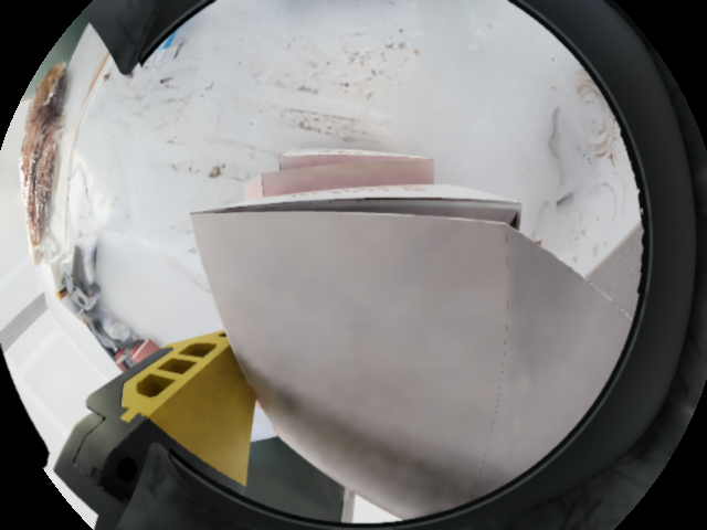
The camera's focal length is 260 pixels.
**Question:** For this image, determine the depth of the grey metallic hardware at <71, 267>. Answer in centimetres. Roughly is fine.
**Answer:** 20 centimetres

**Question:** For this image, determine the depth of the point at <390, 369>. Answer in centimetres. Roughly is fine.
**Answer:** 4 centimetres

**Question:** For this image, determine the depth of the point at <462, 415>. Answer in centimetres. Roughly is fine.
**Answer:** 3 centimetres

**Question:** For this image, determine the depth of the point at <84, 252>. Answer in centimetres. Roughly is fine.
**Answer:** 19 centimetres

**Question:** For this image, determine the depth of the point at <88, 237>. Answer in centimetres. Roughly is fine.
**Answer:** 20 centimetres

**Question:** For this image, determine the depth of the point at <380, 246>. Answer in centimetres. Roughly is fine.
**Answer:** 3 centimetres

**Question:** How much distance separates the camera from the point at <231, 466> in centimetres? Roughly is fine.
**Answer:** 6 centimetres

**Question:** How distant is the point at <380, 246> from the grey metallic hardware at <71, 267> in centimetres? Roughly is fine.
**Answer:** 44 centimetres

